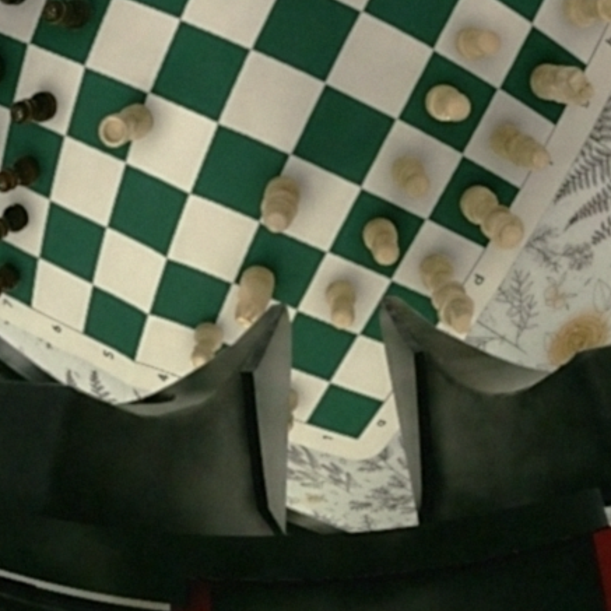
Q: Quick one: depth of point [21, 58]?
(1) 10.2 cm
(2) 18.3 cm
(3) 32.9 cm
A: 2
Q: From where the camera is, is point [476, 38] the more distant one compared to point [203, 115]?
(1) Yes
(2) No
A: 2
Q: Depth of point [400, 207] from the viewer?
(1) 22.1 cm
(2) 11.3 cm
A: 1
